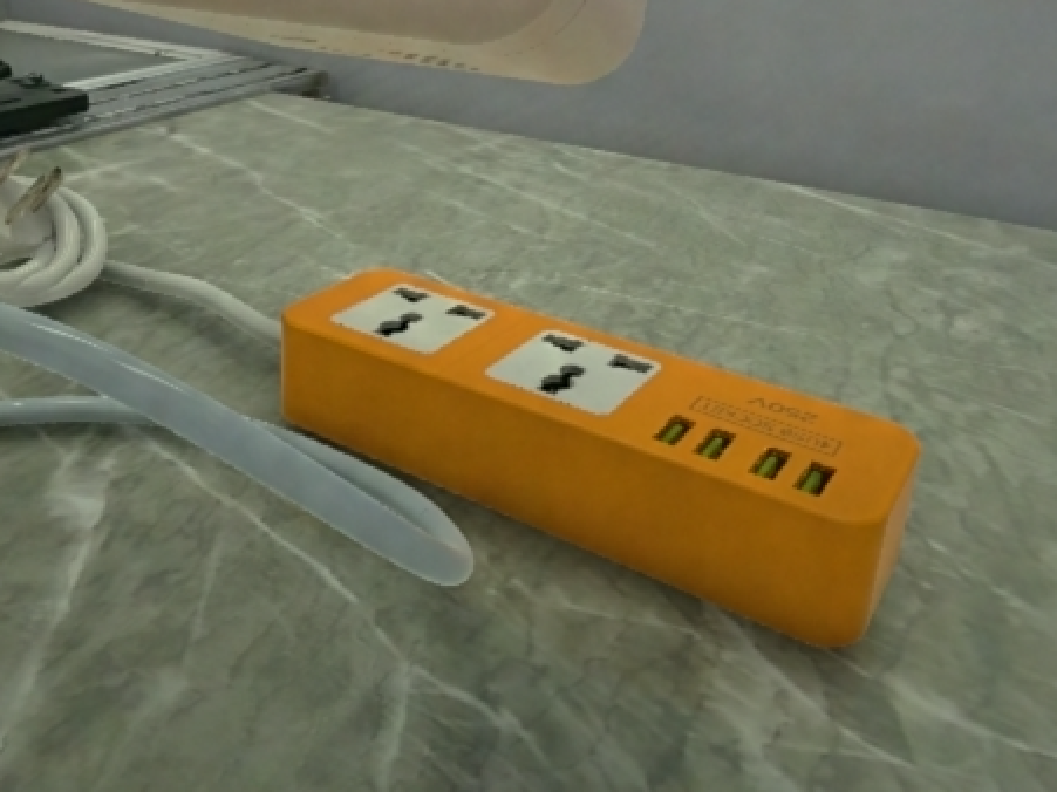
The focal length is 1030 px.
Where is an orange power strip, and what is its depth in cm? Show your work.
Pixel: (624, 420)
Opposite edges: (281, 357), (899, 547)
Apparent size = √((899 − 281)² + (547 − 357)²) = 647 px
True size ≈ 15.6 cm
Depth = focal length × true size ÷ apparent size = 1030 × 15.6 ÷ 647 = 24.8 cm
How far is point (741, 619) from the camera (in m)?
0.220
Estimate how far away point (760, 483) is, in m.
0.213
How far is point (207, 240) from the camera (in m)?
0.422
